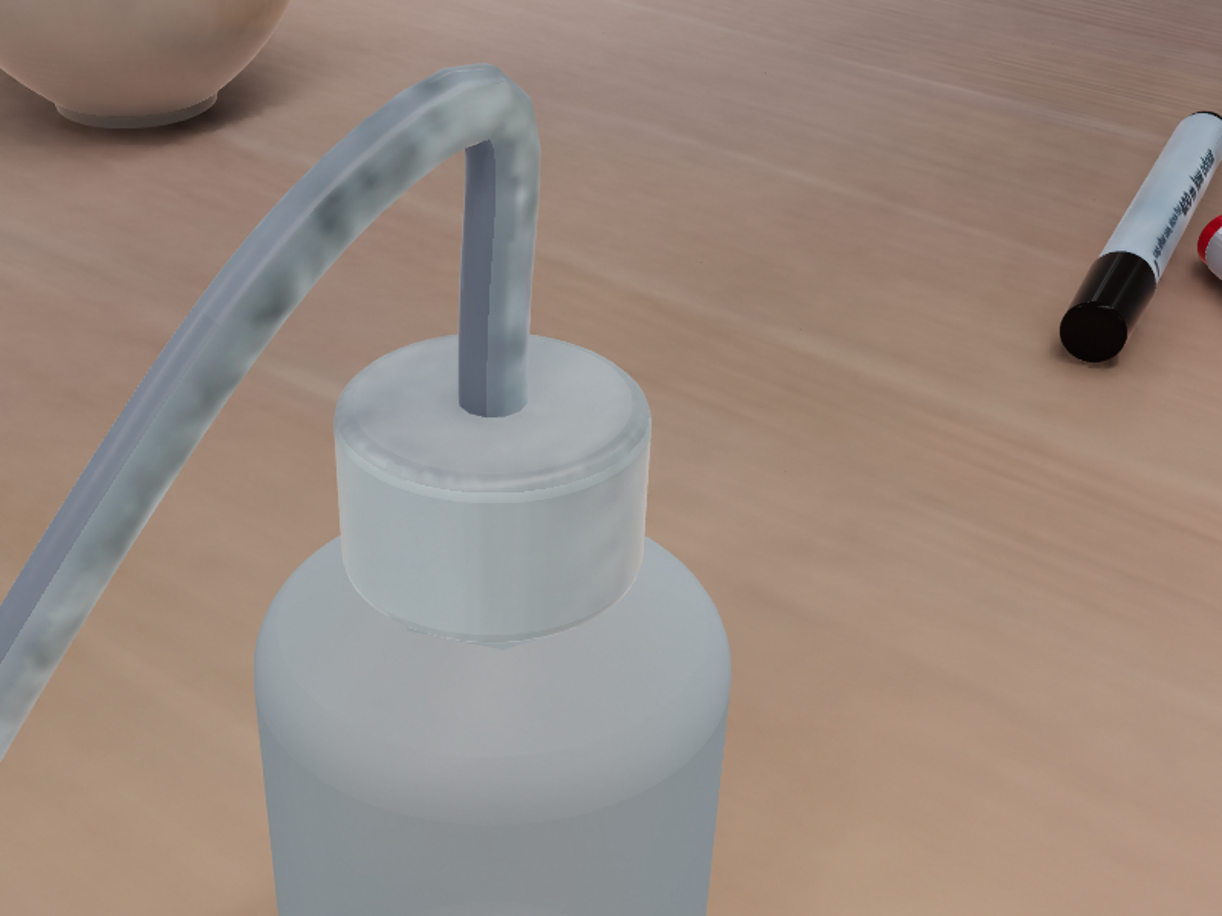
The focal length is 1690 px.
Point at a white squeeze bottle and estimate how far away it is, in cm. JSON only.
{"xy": [572, 802], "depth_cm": 17.1}
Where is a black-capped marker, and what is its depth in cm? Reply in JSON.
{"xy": [1144, 225], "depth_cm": 42.8}
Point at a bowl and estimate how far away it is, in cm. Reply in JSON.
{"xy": [165, 6], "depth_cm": 47.3}
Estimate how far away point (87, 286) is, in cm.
43.4
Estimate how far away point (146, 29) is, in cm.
47.7
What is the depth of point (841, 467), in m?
0.365
